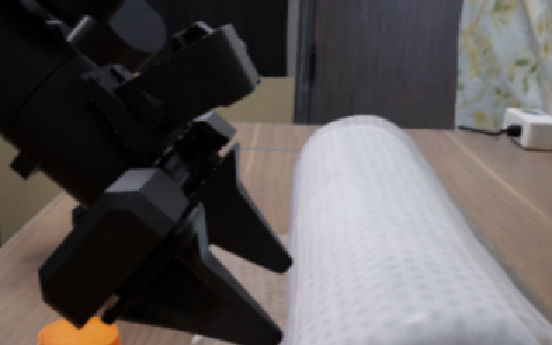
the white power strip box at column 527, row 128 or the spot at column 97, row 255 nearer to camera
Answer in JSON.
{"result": "spot at column 97, row 255"}
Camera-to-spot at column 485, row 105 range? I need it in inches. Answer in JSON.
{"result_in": 53.8}
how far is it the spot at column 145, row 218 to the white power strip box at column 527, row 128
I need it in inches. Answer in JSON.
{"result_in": 39.2}
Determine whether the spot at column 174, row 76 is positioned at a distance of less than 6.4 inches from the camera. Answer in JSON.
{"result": false}
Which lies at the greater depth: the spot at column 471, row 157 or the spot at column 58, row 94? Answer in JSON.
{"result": "spot at column 471, row 157"}
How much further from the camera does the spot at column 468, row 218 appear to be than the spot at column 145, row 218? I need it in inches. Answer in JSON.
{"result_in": 20.9}
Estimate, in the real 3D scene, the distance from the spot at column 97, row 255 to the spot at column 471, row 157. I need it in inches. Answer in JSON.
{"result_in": 35.4}
